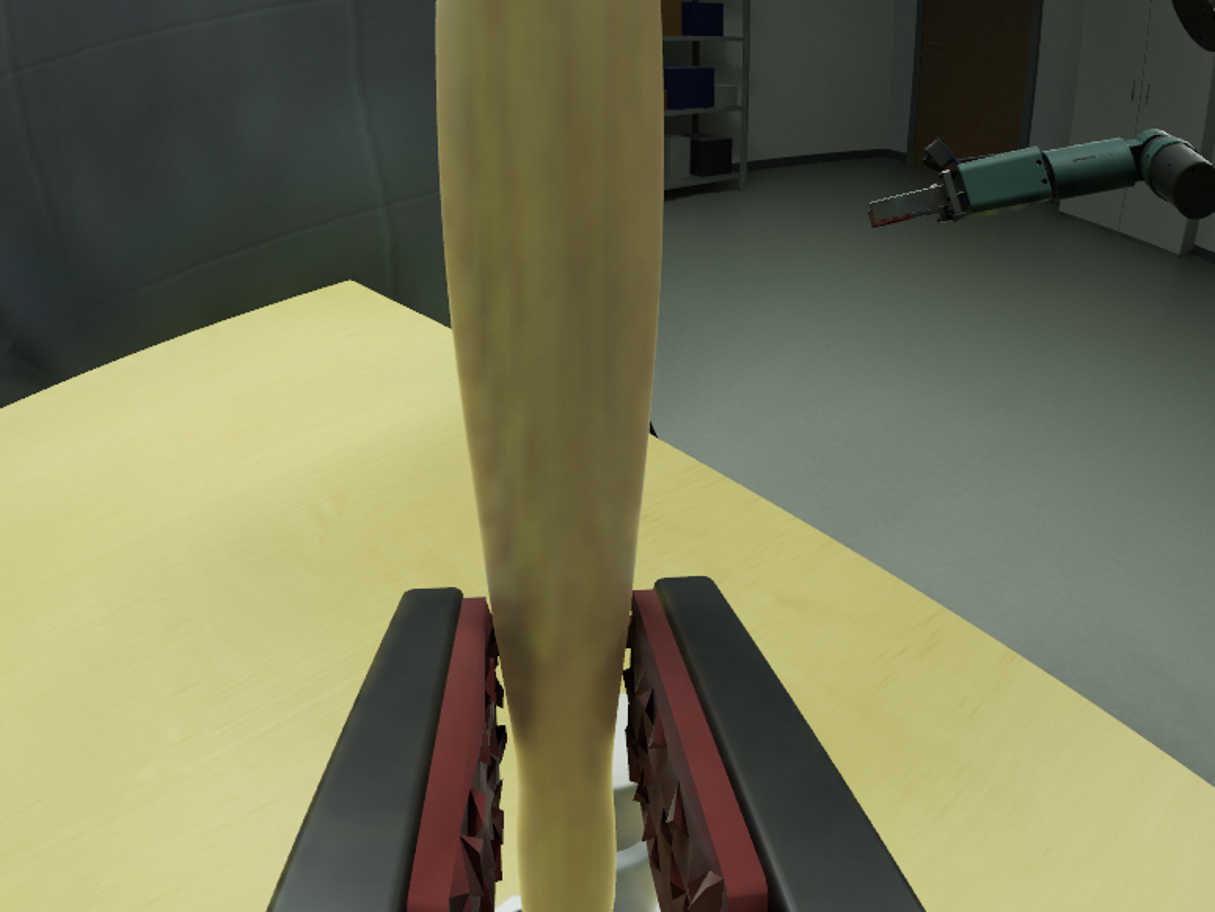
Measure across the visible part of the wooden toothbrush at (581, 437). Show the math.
Physical size ≈ 1.3 cm
Edge pixels: (466, 437), (647, 437)
Size in pixels = 647 - 466 = 181 px
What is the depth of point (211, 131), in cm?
101.3
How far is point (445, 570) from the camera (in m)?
0.50
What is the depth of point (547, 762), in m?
0.07
